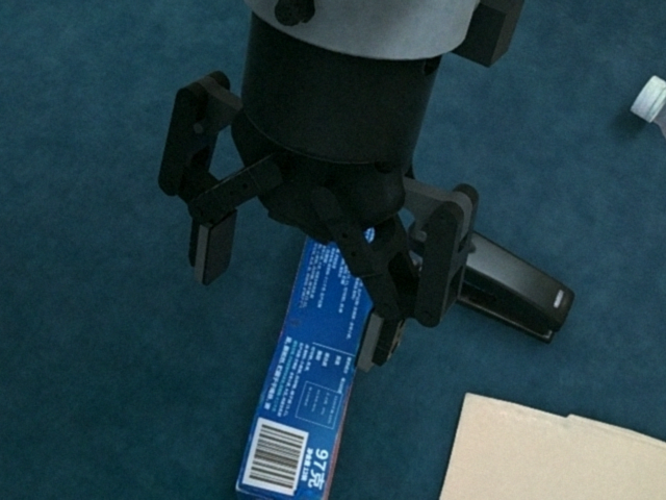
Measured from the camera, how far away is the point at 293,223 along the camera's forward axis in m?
0.380

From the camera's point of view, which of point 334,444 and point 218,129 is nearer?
point 218,129

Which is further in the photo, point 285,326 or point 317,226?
point 285,326

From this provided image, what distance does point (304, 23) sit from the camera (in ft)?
0.946

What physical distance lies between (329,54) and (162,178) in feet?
0.444

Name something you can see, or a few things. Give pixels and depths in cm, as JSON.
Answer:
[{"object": "black stapler", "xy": [528, 292], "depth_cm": 54.4}]

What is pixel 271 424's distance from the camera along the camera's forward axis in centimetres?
49.2

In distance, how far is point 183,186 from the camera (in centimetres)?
40.5

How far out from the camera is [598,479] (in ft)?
1.722

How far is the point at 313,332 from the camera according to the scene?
0.520 m

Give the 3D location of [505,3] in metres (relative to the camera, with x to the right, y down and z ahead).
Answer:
(0.073, -0.104, 0.361)

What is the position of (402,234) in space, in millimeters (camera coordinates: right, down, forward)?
(31, -7, 383)

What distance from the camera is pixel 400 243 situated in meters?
0.380

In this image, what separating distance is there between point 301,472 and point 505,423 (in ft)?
0.464

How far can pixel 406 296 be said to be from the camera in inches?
14.65

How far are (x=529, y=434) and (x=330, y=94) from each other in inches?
12.32

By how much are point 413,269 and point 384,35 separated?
0.421 ft

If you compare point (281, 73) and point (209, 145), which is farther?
point (209, 145)
